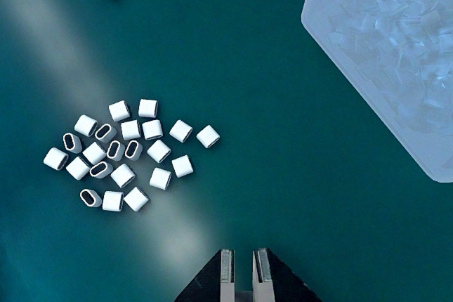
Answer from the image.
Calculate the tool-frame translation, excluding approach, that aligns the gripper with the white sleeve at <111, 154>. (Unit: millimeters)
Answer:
75 millimeters to the left; 34 millimeters up
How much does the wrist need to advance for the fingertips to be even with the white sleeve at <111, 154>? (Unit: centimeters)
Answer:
about 6.7 centimeters
